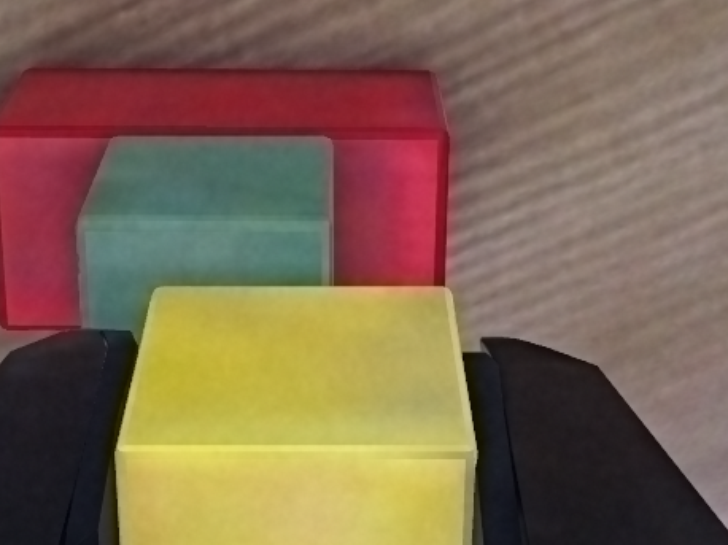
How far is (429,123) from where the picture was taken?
21.4cm

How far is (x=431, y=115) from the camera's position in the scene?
217 mm

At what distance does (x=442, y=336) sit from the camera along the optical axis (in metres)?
0.147

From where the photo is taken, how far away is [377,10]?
23.5 cm

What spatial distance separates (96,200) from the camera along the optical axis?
0.187 metres

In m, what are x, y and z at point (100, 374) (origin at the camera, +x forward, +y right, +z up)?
(0.141, -0.023, -0.009)

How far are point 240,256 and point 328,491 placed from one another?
0.058 m

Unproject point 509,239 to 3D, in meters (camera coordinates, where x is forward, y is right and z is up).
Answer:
(0.249, 0.022, 0.005)

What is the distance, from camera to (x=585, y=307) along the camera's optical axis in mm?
254

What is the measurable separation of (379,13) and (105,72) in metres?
0.040

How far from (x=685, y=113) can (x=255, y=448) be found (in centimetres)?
13.1

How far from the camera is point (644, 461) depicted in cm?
12.9

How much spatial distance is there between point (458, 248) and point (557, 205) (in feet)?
0.053

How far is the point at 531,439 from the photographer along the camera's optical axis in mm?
132

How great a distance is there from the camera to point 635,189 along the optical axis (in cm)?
24.6

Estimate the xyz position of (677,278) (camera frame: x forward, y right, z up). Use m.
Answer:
(0.252, 0.048, -0.001)
